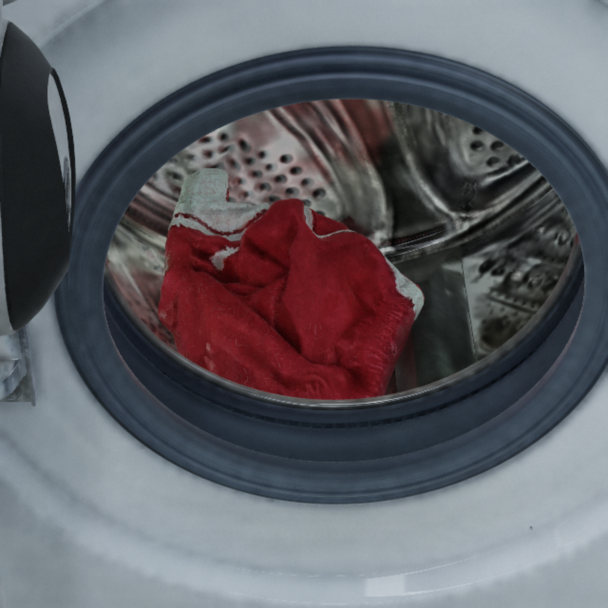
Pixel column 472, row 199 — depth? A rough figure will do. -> 1.3 m
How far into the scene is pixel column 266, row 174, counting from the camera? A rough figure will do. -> 1.3 m
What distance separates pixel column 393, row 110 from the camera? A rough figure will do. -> 1.2 m
